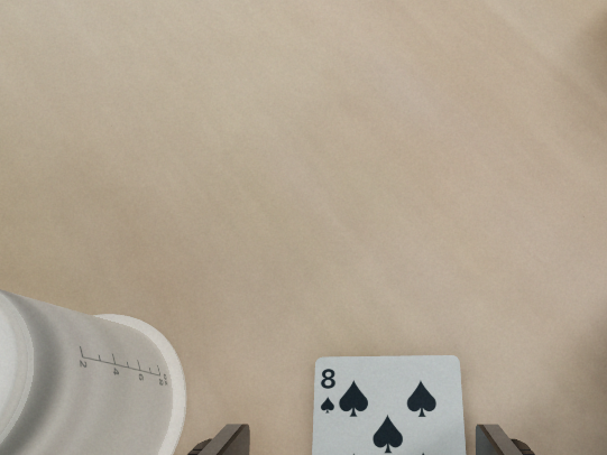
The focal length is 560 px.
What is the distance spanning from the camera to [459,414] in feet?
0.687

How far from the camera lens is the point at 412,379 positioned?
0.217 m

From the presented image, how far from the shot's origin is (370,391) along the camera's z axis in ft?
0.715

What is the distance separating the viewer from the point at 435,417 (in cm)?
21.0

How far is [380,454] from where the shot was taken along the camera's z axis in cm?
20.8
